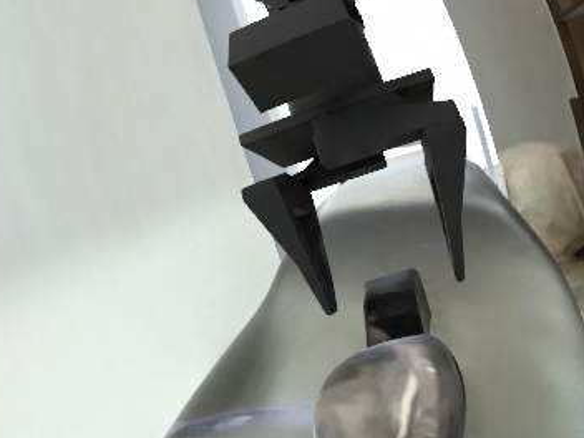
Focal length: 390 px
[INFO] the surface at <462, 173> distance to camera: 7 in
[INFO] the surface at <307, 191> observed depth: 10 in
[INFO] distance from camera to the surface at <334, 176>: 9 in
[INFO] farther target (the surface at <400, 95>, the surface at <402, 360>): the surface at <400, 95>
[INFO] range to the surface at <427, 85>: 7 in
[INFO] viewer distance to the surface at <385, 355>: 5 in
